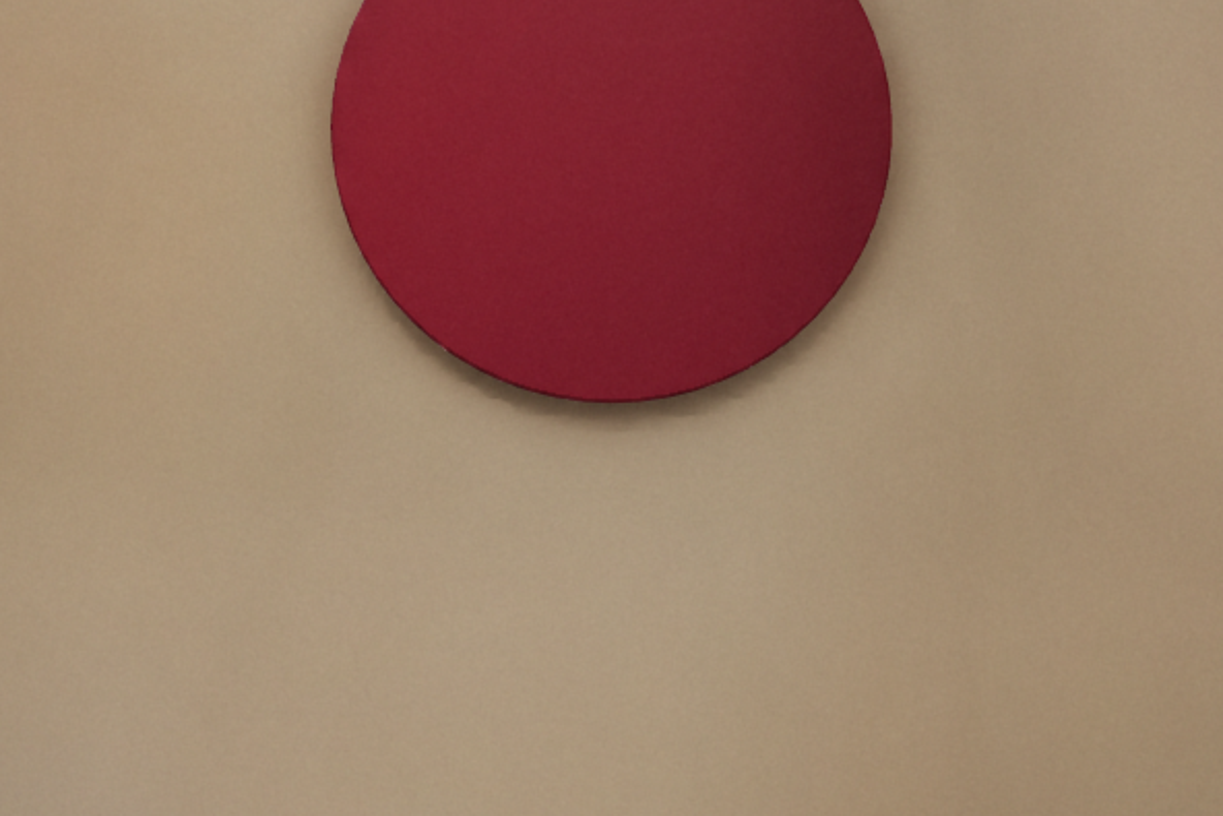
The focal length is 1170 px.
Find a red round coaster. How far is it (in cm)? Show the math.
Location: (593, 89)
Edges: (330, 129), (891, 129)
Size in pixels = 891 - 330 = 561 px
True size ≈ 9.3 cm
Depth = focal length × true size / size in pixels = 1170 × 9.3 / 561 = 19.4 cm
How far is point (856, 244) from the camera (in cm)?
18.9
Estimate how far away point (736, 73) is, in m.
0.194
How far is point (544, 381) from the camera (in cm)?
19.0
